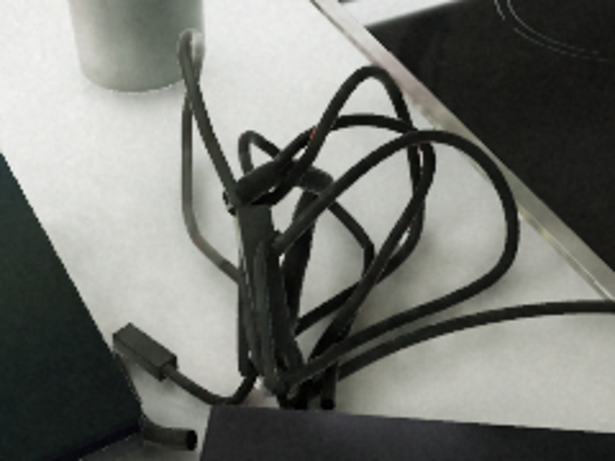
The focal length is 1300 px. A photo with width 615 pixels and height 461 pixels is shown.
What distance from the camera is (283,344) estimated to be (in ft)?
1.70

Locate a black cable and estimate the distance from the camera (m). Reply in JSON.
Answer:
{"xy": [262, 321], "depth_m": 0.511}

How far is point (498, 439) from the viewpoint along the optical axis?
49.3 centimetres

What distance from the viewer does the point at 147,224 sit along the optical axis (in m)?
0.64

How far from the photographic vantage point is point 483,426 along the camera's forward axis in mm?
498

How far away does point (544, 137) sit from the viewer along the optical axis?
679 mm

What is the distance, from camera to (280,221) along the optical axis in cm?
63.9

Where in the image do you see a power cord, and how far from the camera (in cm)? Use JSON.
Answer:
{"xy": [313, 147], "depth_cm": 55.7}
